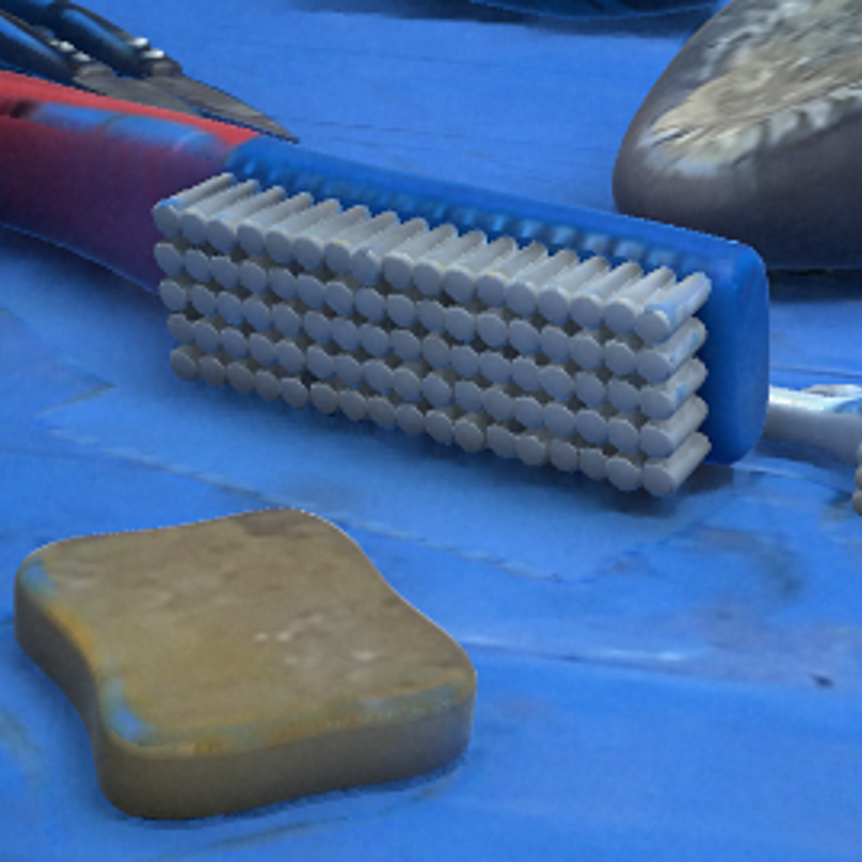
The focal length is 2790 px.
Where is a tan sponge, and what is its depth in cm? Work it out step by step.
Location: (181, 658)
Edges: (61, 689), (447, 632)
Apparent span = sqrt((447 - 61)^2 + (689 - 632)^2) = 390 px
True span: about 4.2 cm
Depth = focal length * true span / apparent span = 2790 * 4.2 / 390 = 30.0 cm
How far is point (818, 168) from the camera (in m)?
0.422
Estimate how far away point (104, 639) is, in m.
0.299
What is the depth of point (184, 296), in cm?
38.3
